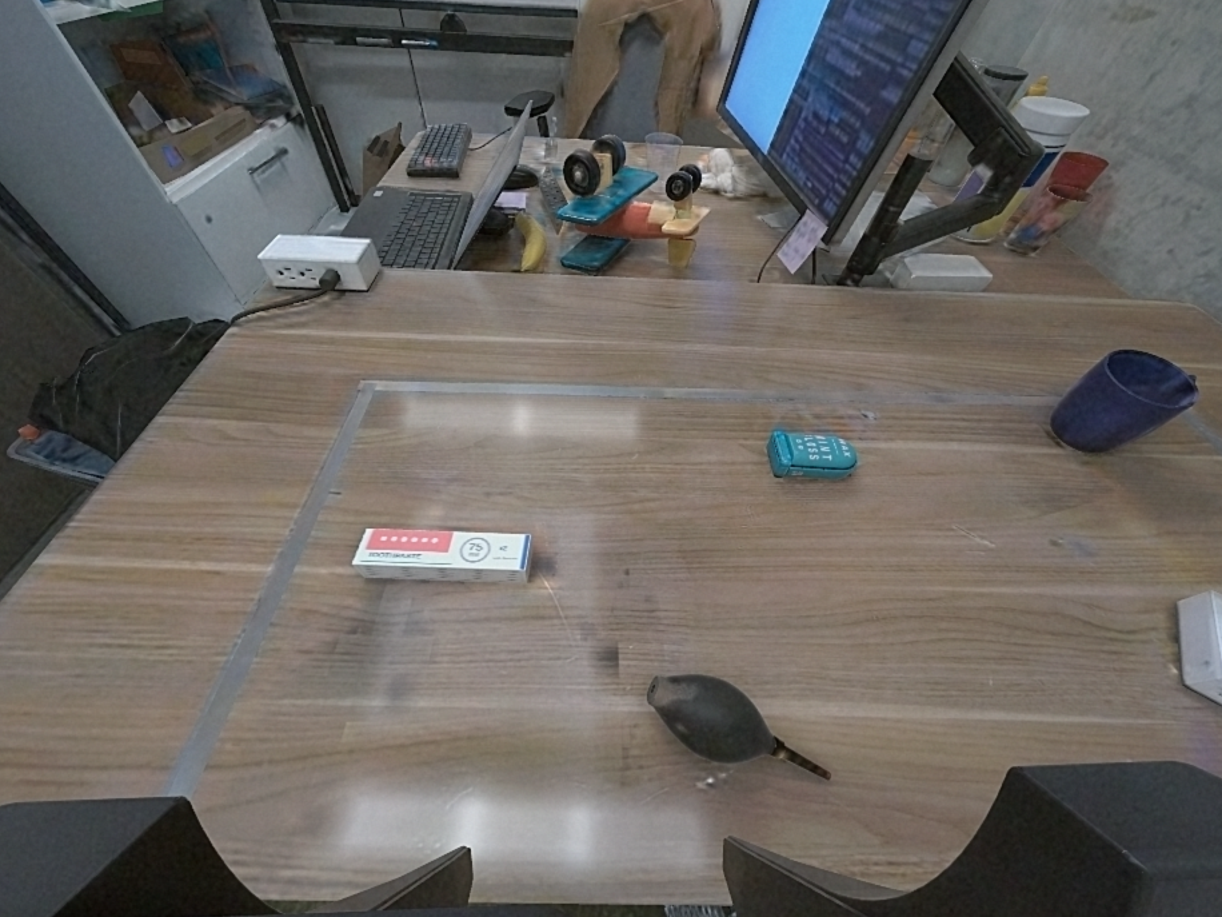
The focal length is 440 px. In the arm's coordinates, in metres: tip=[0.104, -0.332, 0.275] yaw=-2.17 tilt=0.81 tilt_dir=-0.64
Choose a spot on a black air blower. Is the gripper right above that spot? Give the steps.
Black air blower: at (718, 721)
Spot straight below the gripper: (582, 823)
Gap right in the picture ≈ 0.088 m
Gap up in the picture ≈ 0.052 m
Picture right, in the arm's axes = (cos(yaw), sin(yaw)) = (cos(-2.17), sin(-2.17)) = (-0.564, -0.826)
Picture up, in the arm's axes = (-sin(yaw), cos(yaw)) = (0.826, -0.564)
Move = gap right × picture right + gap up × picture up = 0.088 × (-0.564, -0.826) + 0.052 × (0.826, -0.564) = (-0.007, -0.102) m
New position = tip + move = (0.104, -0.332) + (-0.007, -0.102) = (0.097, -0.434) m
Length of the move = √((-0.007)² + (-0.102)²) = 0.102 m
Lined up (within 0.02 m)? 0.102 ≥ 0.02, so no
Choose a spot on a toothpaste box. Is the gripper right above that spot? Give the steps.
Toothpaste box: at (382, 551)
Spot straight below the gripper: (582, 823)
Gap right in the picture ≈ -0.170 m
Gap up in the picture ≈ 0.190 m
Picture right, in the arm's axes = (cos(yaw), sin(yaw)) = (cos(-2.17), sin(-2.17)) = (-0.564, -0.826)
Picture up, in the arm's axes = (-sin(yaw), cos(yaw)) = (0.826, -0.564)
Move = gap right × picture right + gap up × picture up = -0.170 × (-0.564, -0.826) + 0.190 × (0.826, -0.564) = (0.253, 0.033) m
New position = tip + move = (0.104, -0.332) + (0.253, 0.033) = (0.357, -0.299) m
Length of the move = √(0.253² + 0.033²) = 0.255 m
Lined up (within 0.02 m)? 0.255 ≥ 0.02, so no
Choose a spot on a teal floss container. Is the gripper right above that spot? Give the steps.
Teal floss container: at (805, 447)
Spot straight below the gripper: (582, 823)
Gap right in the picture ≈ 0.237 m
Gap up in the picture ≈ 0.306 m
Picture right, in the arm's axes = (cos(yaw), sin(yaw)) = (cos(-2.17), sin(-2.17)) = (-0.564, -0.826)
Picture up, in the arm's axes = (-sin(yaw), cos(yaw)) = (0.826, -0.564)
Move = gap right × picture right + gap up × picture up = 0.237 × (-0.564, -0.826) + 0.306 × (0.826, -0.564) = (0.119, -0.368) m
New position = tip + move = (0.104, -0.332) + (0.119, -0.368) = (0.223, -0.700) m
Length of the move = √(0.119² + (-0.368)²) = 0.387 m
Lined up (within 0.02 m)? 0.387 ≥ 0.02, so no
